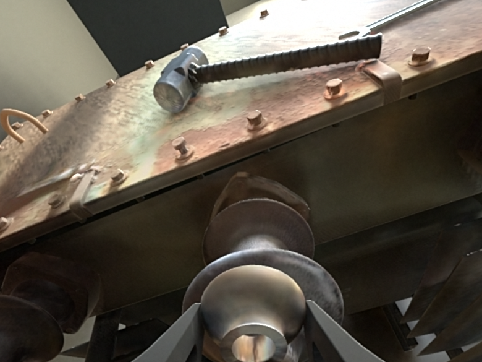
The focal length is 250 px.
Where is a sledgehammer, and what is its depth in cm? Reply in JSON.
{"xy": [178, 90], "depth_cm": 34.5}
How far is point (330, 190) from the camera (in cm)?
36.6
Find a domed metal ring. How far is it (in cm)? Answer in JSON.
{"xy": [251, 294], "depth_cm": 8.7}
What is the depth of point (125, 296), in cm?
45.6
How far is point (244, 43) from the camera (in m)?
0.467
